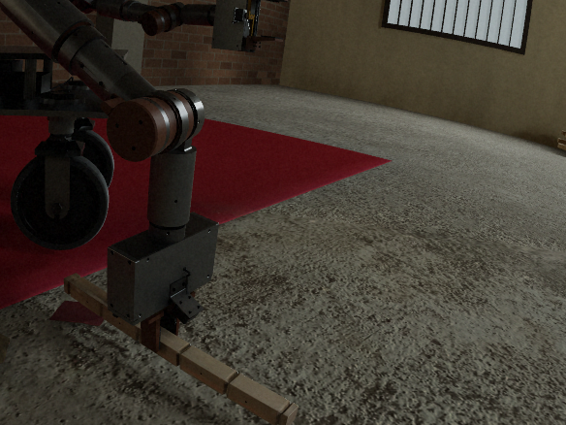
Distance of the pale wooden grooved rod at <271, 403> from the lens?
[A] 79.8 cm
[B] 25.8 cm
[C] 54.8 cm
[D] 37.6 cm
[C] 54.8 cm
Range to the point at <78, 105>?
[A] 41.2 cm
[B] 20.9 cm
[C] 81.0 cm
[C] 81.0 cm
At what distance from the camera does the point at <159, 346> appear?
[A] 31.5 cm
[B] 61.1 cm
[B] 61.1 cm
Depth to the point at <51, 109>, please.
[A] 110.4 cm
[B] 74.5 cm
[B] 74.5 cm
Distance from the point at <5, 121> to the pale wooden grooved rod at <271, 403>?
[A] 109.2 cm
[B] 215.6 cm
[B] 215.6 cm
